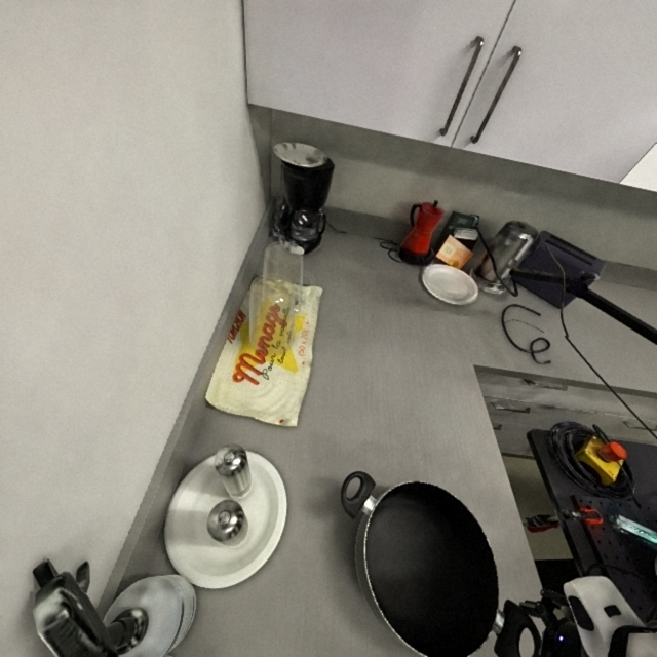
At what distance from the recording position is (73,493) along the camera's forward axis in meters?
0.33

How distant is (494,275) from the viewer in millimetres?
1139

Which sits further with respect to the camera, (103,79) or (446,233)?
(446,233)

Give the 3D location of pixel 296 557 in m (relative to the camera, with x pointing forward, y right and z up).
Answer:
(0.556, -0.063, -0.445)

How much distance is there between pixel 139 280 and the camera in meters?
0.39

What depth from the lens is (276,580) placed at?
0.53 meters

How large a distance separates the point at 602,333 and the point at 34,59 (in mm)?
1632

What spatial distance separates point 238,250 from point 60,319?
2.030ft

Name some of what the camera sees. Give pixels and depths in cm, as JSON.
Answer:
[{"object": "black pot", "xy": [438, 590], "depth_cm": 55.8}, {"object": "stop button", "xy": [601, 454], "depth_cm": 68.2}, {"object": "printed towel", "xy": [236, 371], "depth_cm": 78.1}]

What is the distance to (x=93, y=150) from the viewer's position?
11.00 inches

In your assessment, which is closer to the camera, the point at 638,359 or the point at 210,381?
the point at 210,381

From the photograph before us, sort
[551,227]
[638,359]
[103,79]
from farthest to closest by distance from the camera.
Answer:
[551,227] → [638,359] → [103,79]

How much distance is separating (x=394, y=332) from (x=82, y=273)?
2.733ft

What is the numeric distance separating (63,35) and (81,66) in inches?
0.85

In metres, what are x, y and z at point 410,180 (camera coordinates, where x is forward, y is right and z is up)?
(1.127, 0.321, 0.583)

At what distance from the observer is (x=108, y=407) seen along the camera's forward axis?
0.36 metres

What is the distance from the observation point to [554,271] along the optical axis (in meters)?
1.14

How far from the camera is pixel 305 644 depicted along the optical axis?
0.49 meters
